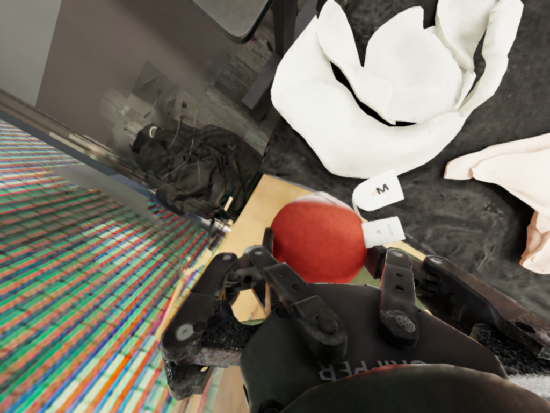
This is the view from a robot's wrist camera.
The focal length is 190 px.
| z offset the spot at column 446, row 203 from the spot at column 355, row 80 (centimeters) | 7 |
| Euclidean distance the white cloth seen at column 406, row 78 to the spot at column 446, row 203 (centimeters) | 19 |
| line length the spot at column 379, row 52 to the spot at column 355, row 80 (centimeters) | 3 |
